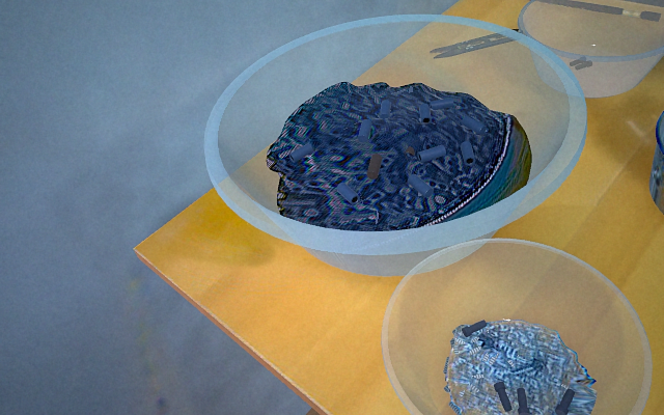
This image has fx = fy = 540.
For my depth test, please say which of the point at 541,412 and the point at 391,166 is the farther object.
Depth comparison of the point at 541,412 and the point at 391,166: the farther is the point at 391,166.
For my depth test, please say which of the point at 423,173 and the point at 388,91 is the farther object.
Depth comparison of the point at 423,173 and the point at 388,91: the farther is the point at 388,91.
For my depth test, please say which of the point at 558,360 and the point at 384,187 is the farther object.
Depth comparison of the point at 558,360 and the point at 384,187: the farther is the point at 384,187.
what is distance between the point at 388,91 and the point at 391,166
The distance separating the point at 388,91 and the point at 391,166 is roughly 13.6 cm.
Give me the range from the camera to the point at 451,351.
The z-distance from the camera to the point at 451,351 is 34.8 cm.
What's the 3D distance the point at 384,187 to the point at 423,173?
Between the point at 384,187 and the point at 423,173, the distance is 3.1 cm.
